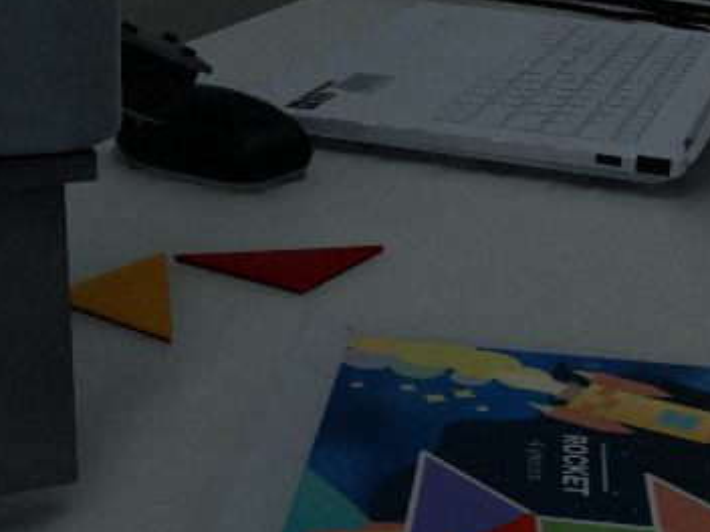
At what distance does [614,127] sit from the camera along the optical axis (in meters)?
0.695

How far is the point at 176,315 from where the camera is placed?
508 millimetres

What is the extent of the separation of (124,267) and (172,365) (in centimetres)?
8.2

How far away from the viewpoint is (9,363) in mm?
358

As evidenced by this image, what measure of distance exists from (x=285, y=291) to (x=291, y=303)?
12mm

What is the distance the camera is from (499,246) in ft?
1.918

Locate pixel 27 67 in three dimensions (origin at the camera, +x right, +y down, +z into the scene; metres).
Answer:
(-0.063, -0.038, 0.289)

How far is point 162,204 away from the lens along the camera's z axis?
62.0cm

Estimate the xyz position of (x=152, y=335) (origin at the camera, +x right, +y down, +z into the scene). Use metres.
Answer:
(-0.068, 0.024, 0.487)

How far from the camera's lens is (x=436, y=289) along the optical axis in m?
0.539

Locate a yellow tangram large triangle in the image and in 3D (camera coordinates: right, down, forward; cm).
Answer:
[115, 297], at (-8.3, 1.1, 51.1)

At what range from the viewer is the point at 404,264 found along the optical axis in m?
0.561

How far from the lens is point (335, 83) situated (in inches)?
30.16

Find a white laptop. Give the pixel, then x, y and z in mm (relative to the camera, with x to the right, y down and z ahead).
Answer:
(592, 109), at (121, -80, 727)

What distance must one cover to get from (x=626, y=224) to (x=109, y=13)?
36.1cm

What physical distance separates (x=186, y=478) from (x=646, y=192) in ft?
1.093
